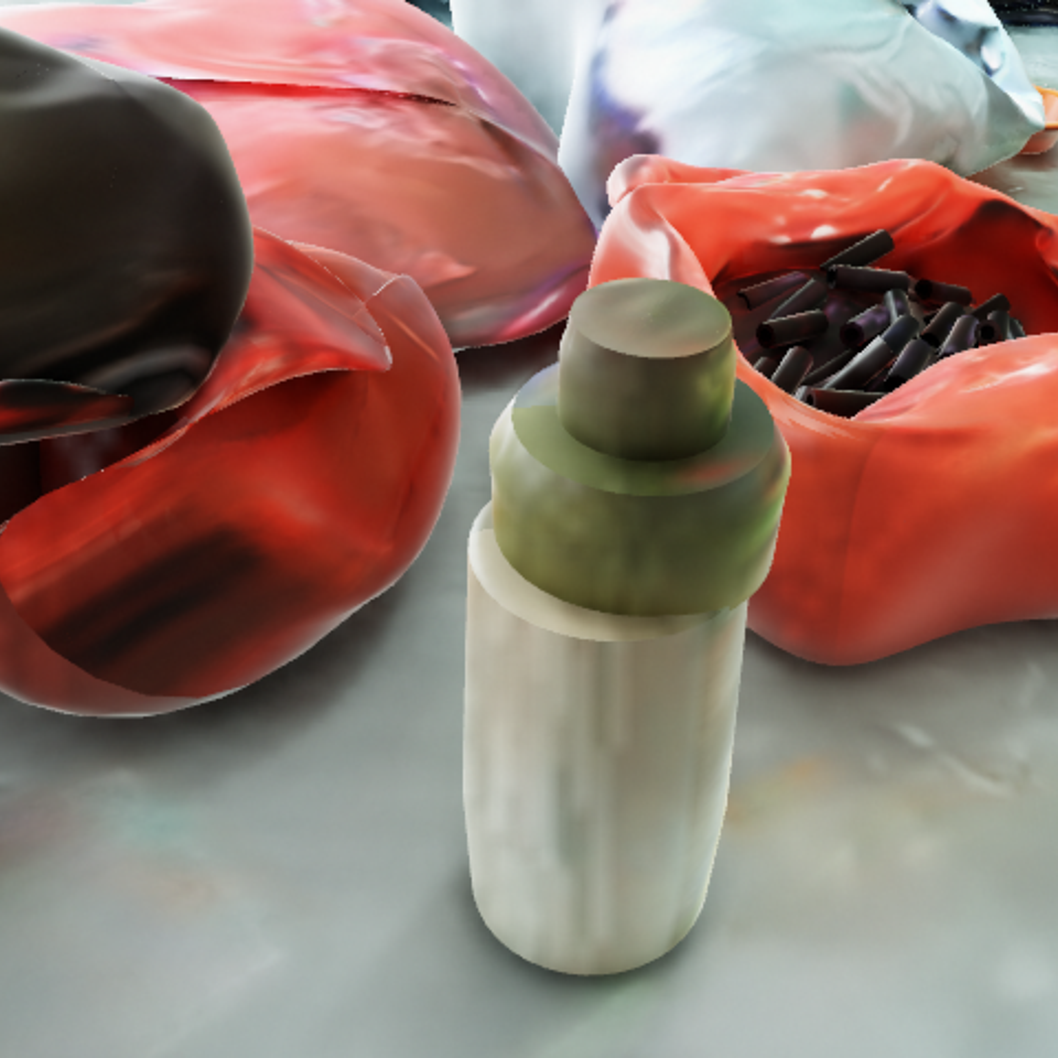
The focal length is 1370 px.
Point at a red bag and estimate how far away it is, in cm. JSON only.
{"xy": [201, 503], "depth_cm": 40.7}
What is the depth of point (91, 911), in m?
0.395
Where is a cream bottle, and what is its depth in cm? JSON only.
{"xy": [640, 781], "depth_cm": 34.0}
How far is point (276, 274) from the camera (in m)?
0.446
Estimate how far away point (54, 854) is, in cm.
41.0
